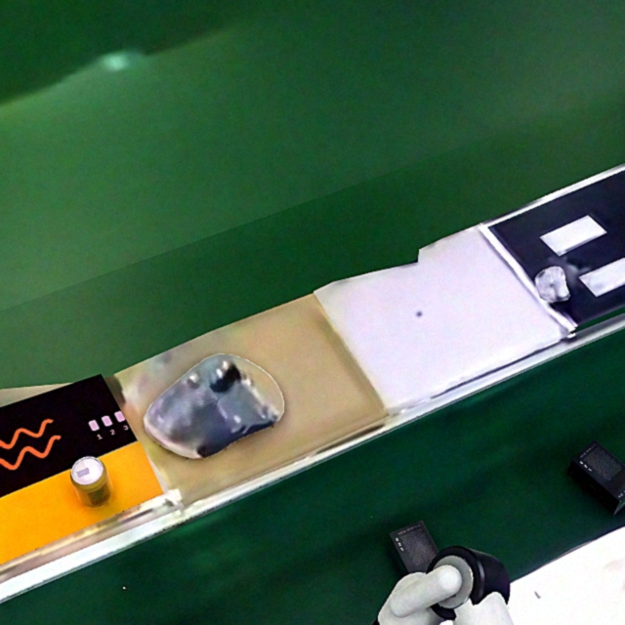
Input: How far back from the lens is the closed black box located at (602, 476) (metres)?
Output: 1.95 meters
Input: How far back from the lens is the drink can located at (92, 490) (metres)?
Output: 1.92 meters
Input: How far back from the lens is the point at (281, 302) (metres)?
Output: 3.22 meters
